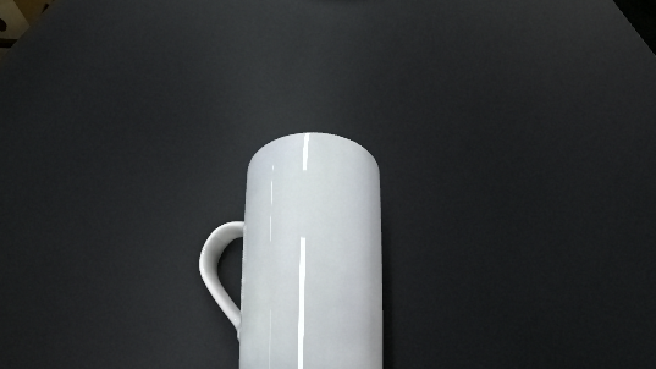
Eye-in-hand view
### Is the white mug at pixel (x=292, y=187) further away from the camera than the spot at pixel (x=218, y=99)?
no

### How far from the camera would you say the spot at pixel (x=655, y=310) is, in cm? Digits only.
23.0

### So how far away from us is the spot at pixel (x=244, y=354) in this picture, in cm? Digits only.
15.3

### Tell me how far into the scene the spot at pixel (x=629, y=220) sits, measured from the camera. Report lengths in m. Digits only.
0.278

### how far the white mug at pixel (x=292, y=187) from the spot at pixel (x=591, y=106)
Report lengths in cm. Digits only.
32.8

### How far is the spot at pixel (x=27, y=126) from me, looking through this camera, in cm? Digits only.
32.6

